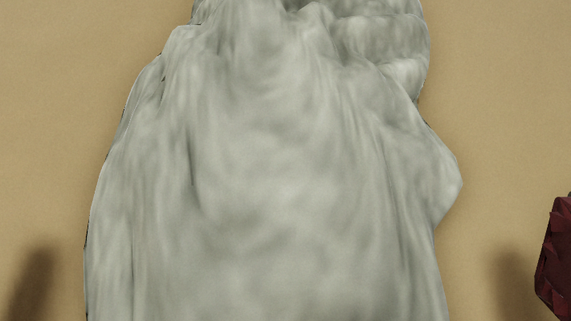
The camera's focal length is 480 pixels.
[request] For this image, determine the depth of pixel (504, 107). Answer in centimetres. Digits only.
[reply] 12.4
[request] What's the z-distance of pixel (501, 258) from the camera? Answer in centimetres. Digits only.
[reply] 10.2
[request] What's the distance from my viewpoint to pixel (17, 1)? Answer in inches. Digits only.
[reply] 5.4
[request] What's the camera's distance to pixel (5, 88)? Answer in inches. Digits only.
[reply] 4.8
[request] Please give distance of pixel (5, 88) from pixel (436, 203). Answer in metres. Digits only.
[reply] 0.108
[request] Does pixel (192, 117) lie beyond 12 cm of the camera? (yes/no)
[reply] no
